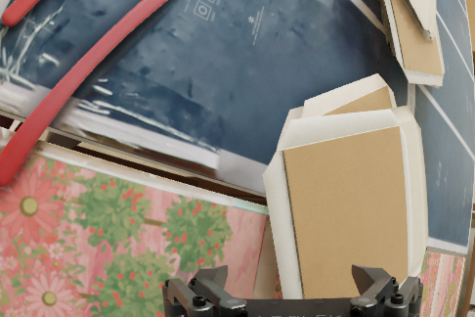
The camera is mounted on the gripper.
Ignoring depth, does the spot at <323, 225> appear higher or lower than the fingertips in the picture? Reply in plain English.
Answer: The spot at <323, 225> is higher in the picture.
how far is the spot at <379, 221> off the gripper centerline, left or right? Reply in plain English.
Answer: Just about 8.9 centimetres right.
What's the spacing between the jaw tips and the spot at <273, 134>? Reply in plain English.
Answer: Approximately 11.3 centimetres.
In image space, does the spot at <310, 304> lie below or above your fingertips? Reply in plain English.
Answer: The spot at <310, 304> appears below the fingertips in the image.
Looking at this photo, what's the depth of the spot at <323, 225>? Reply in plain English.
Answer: 24.0 centimetres or so.
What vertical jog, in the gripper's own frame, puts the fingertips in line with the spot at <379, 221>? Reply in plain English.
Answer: The gripper should go 2.2 centimetres up.
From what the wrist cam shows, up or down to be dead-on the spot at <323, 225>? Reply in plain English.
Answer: It's up.
